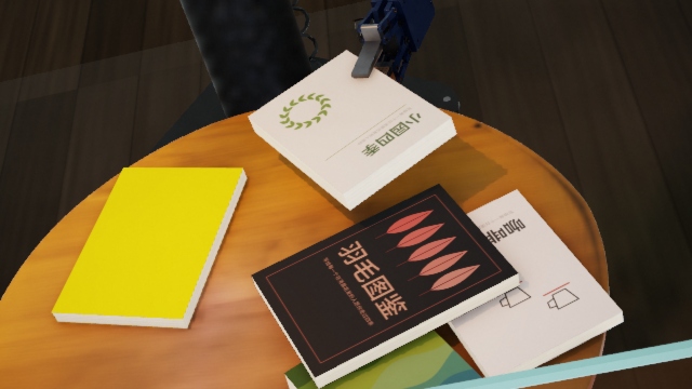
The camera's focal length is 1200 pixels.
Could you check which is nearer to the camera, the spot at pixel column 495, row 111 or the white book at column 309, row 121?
Should be the white book at column 309, row 121.
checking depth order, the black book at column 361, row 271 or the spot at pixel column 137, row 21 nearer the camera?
The black book at column 361, row 271 is closer.
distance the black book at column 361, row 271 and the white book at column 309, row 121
That's roughly 0.21 meters.
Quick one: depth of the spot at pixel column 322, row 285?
Looks like 1.26 meters.
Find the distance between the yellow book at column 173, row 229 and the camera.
1.41 meters, roughly.
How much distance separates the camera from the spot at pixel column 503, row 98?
The spot at pixel column 503, row 98 sits about 2.58 meters away.
